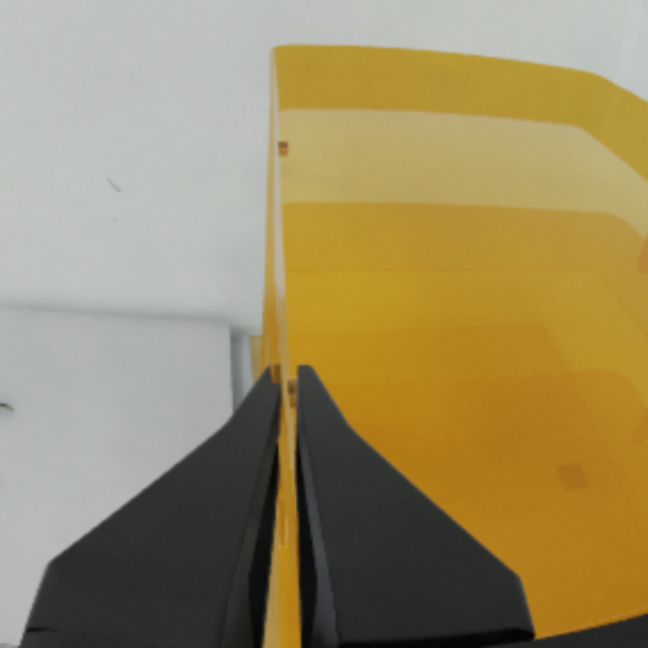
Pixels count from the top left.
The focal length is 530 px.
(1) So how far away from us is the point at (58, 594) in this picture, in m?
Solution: approximately 0.041 m
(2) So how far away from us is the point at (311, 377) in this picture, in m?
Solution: approximately 0.105 m
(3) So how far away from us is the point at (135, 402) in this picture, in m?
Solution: approximately 0.464 m
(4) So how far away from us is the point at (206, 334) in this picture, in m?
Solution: approximately 0.547 m
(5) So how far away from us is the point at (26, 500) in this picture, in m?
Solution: approximately 0.364 m
